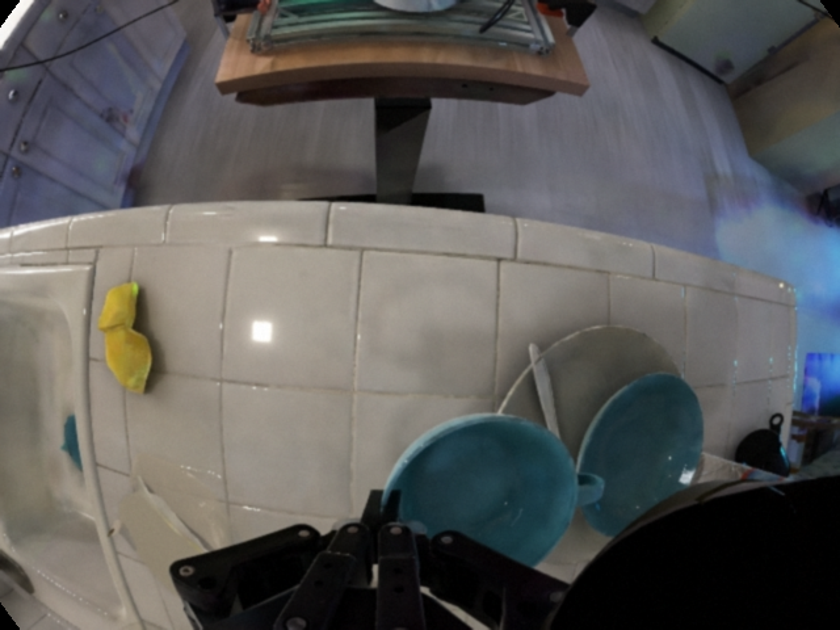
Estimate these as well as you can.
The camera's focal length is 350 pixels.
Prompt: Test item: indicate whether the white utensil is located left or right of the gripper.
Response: Right.

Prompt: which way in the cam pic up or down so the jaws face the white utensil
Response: Up.

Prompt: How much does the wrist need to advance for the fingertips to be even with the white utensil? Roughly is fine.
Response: Roughly 9 cm.

